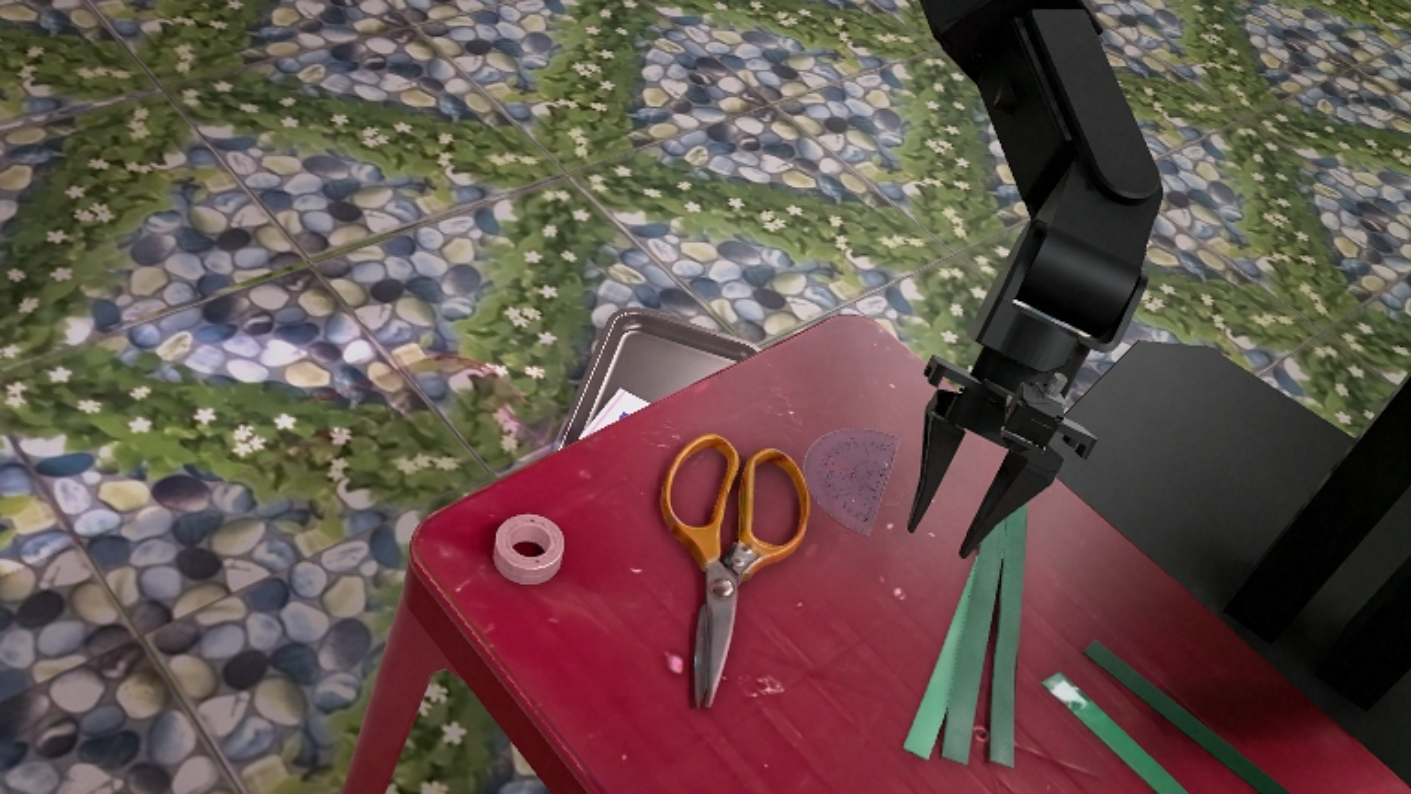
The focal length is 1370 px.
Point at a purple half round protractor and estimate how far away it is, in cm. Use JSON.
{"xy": [840, 486], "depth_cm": 93.1}
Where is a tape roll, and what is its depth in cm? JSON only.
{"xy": [528, 565], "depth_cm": 81.5}
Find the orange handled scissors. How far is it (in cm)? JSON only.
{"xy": [711, 612], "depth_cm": 82.8}
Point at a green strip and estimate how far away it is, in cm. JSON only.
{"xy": [1002, 739], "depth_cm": 81.3}
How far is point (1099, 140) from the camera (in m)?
0.811
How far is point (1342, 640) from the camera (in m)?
1.218
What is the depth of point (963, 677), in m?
0.839
